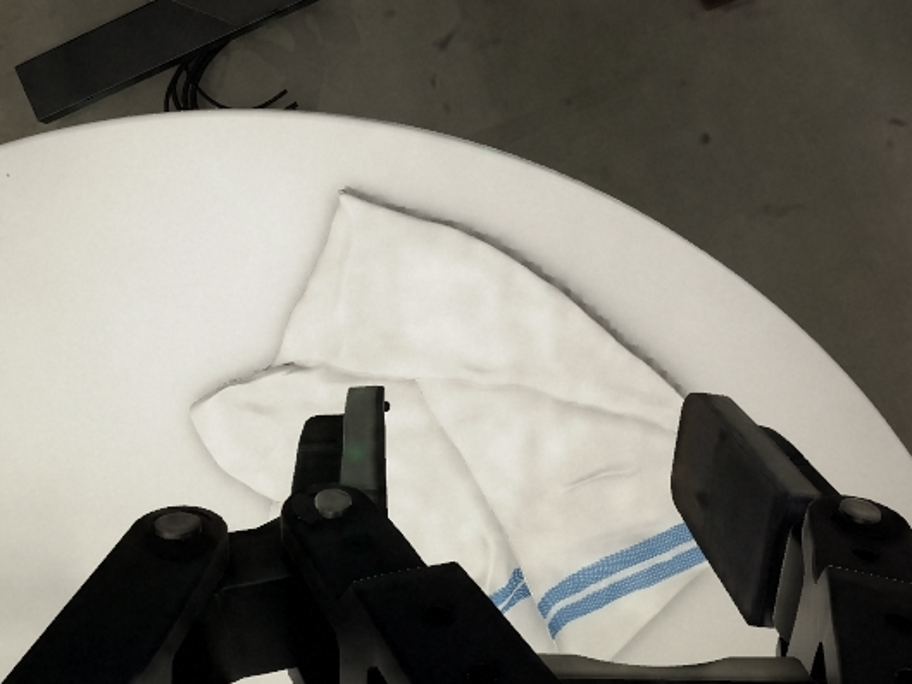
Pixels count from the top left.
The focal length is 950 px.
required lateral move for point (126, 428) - Left.
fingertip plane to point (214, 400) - 31.5 cm.
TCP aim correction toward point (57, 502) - Left by 20.3 cm; down by 20.5 cm.
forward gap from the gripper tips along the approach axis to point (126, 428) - 33.0 cm.
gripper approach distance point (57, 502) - 32.8 cm.
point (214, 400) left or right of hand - Left.
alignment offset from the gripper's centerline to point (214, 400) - Left by 10.7 cm; down by 13.6 cm.
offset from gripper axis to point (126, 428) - Left by 15.9 cm; down by 15.9 cm.
